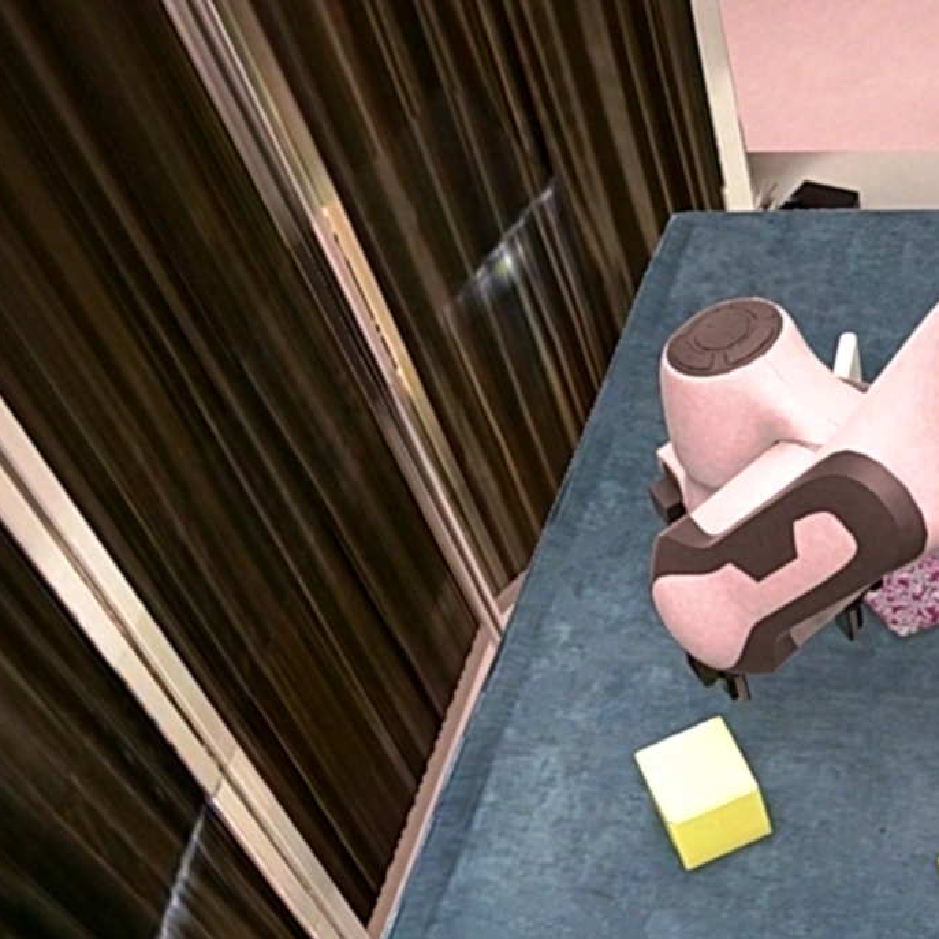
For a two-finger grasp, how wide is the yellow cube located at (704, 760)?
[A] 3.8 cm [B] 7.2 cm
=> [B]
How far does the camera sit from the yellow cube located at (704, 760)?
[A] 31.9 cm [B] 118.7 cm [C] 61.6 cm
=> [B]
